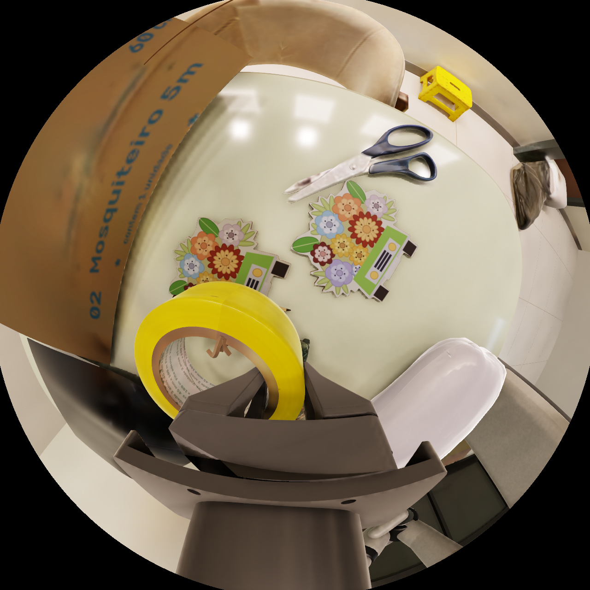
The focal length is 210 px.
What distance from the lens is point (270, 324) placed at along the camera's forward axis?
0.108m

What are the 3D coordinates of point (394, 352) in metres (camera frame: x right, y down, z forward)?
(0.118, 0.068, 0.221)

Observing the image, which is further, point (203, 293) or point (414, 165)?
point (414, 165)

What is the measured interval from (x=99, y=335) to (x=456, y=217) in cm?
45.6

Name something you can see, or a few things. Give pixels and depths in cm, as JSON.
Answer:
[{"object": "flower truck cutout", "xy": [363, 223], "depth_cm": 17.6}, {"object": "yellow folding stool", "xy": [424, 98], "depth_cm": 63.6}, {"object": "blue handled scissors", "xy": [400, 165], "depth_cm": 15.6}, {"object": "yellow tape roll", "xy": [155, 338], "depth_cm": 10.4}, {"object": "dark crumpled bag", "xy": [520, 223], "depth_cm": 81.5}]

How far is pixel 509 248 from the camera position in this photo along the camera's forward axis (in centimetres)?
18.7

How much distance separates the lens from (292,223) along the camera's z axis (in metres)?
0.179

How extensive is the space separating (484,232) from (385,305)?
0.176 m

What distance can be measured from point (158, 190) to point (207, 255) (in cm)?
9.1

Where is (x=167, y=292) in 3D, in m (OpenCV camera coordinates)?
(-0.135, -0.003, 0.192)

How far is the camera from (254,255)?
182mm

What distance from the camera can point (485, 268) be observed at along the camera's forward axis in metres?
0.195

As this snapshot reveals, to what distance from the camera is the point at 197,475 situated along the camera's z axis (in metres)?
0.036

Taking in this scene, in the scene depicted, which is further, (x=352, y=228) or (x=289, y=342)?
(x=352, y=228)

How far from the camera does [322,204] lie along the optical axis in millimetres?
171

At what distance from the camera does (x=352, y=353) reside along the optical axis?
0.218m

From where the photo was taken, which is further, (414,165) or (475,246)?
(475,246)

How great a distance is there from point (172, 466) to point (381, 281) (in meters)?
0.205
